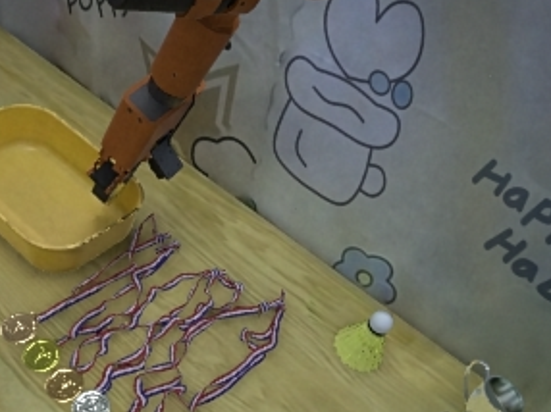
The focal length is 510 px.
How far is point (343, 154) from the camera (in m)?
0.640
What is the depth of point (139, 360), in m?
0.567
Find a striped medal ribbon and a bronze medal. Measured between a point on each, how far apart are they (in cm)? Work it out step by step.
Striped medal ribbon: pixel (145, 270), depth ≈ 64.4 cm
Bronze medal: pixel (70, 384), depth ≈ 52.9 cm
Offset in the image plane ≈ 12.7 cm
Depth offset = 64.4 - 52.9 = 11.5 cm
Distance = √(offset in the image plane² + depth offset²) = √(12.7² + 11.5²) = 17.1 cm
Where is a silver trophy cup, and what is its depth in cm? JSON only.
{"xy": [492, 409], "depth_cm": 48.3}
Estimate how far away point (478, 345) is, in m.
0.654
